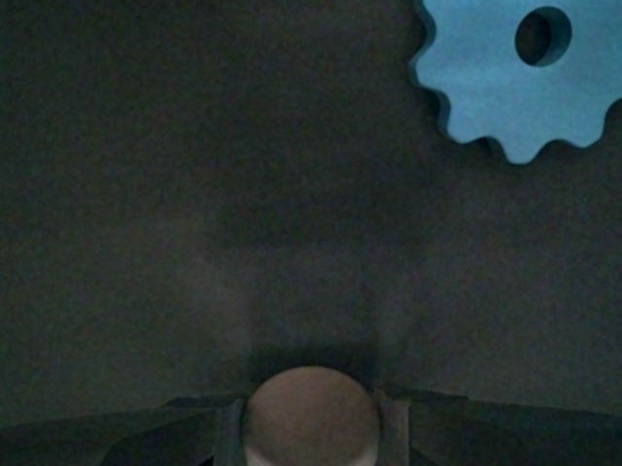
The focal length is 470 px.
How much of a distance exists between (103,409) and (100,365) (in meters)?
0.015

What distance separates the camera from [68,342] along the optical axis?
5.18 inches

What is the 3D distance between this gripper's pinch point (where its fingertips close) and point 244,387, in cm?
2.1

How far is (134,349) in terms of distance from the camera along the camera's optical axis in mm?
132

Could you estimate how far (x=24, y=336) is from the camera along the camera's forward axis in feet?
0.430

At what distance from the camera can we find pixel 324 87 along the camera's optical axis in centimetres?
10.9

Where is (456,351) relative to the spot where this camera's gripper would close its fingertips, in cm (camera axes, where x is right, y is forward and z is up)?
(4.1, 0.5, 1.2)

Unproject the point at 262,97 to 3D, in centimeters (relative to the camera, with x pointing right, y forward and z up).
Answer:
(-1.1, 11.0, 3.2)

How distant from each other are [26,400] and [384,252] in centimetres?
11.3

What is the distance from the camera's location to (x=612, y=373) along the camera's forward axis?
0.441 ft

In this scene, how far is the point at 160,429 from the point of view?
2.71 inches

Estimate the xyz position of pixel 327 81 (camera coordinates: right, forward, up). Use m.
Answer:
(0.004, 0.109, 0.035)

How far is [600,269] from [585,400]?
0.042m

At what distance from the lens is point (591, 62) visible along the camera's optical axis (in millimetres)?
98

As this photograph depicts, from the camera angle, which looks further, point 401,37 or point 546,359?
point 546,359

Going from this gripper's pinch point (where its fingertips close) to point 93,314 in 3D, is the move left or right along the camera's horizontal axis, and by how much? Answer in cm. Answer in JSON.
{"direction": "left", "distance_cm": 6.0}

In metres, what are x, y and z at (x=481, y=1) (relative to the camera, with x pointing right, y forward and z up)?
(0.035, 0.095, 0.047)

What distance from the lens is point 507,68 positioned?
9.9cm

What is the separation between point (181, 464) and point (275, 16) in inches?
3.62

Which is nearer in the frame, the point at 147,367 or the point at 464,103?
the point at 464,103

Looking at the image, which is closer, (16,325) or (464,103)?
(464,103)

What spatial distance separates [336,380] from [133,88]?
89 mm

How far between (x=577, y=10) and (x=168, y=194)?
0.326 ft

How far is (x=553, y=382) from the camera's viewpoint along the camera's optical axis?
136 mm
